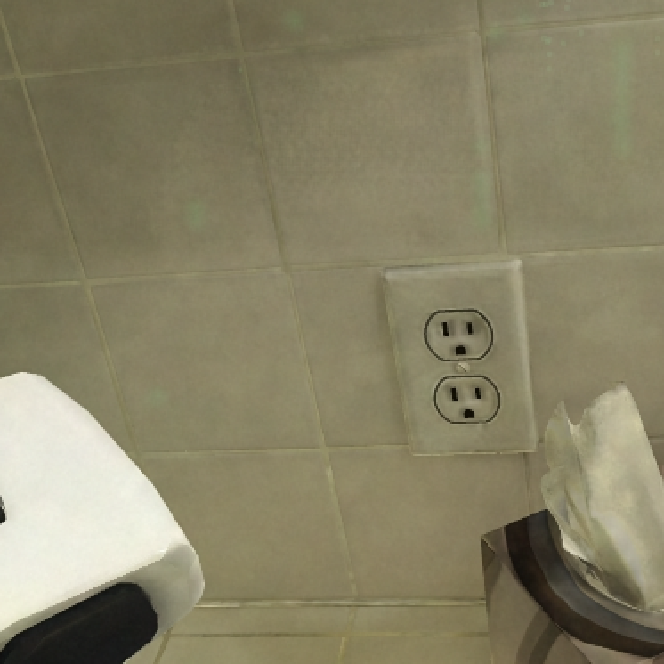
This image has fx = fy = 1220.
Please tell me whether point (198, 590) or point (595, 549) is farther from the camera.
Answer: Point (595, 549) is the farther one.
what's the real distance the tissue seen at (591, 488) to point (563, 198)
Answer: It's about 15 centimetres.
I need to know which is nearer the camera, the tissue seen at (591, 488) or point (29, 413).
Answer: Point (29, 413) sits closer.
Judging by depth only, is point (437, 216) nearer to the viewer than point (48, 597)? Reply YES or NO.
Answer: NO
please estimate depth for point (563, 198)
Answer: 57 centimetres, roughly.
Point (533, 209) — depth?
Answer: Looks like 58 centimetres.
Please give distance of point (533, 209) from point (198, 590).
Answer: Approximately 39 centimetres.
